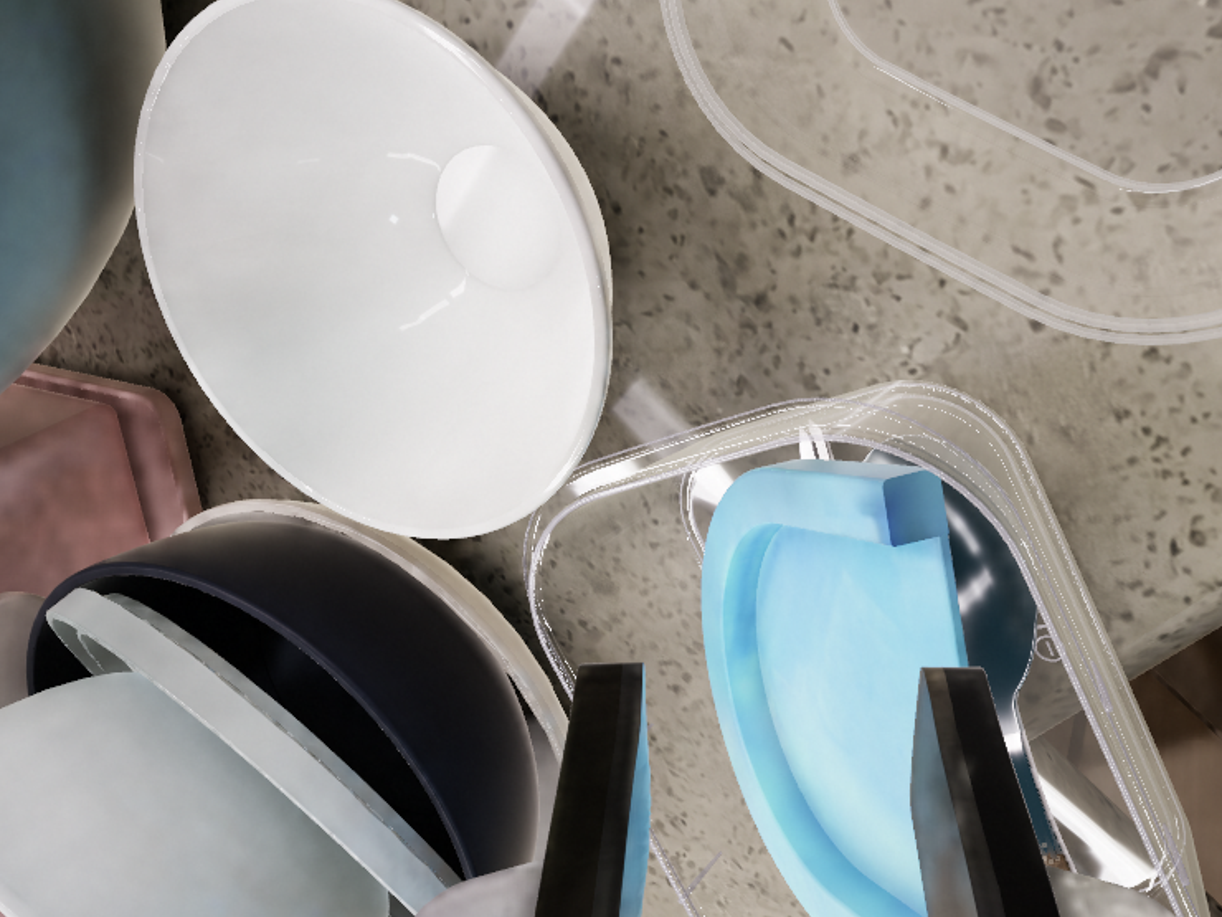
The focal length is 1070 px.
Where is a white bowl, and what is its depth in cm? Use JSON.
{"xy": [350, 215], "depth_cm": 28.5}
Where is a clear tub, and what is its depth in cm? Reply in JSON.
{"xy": [1067, 52], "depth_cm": 21.7}
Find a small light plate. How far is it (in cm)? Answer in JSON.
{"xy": [195, 676], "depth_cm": 25.2}
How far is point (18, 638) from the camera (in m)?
0.331
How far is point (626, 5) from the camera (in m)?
0.254
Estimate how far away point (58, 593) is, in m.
0.301
